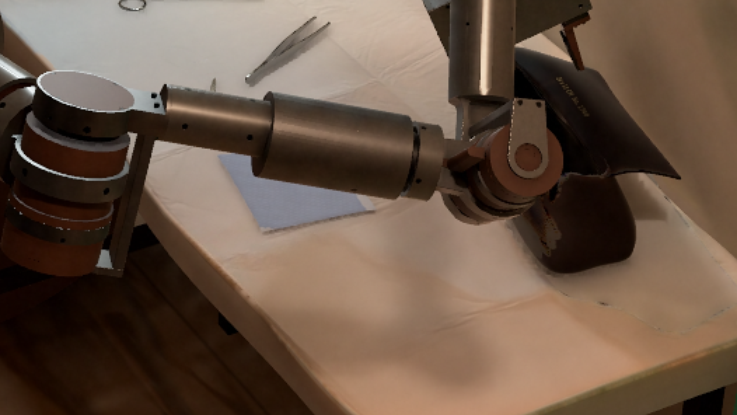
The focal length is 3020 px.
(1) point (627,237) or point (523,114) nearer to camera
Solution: Point (523,114).
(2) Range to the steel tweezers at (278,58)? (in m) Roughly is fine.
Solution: 3.3 m.
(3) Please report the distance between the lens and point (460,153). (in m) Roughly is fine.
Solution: 2.5 m.
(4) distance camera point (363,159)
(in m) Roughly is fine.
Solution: 2.5 m.
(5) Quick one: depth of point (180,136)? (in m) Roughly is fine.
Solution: 2.5 m.
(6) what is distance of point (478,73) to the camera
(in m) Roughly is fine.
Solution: 2.6 m.
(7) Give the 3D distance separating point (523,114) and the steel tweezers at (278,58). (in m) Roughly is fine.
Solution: 0.8 m.
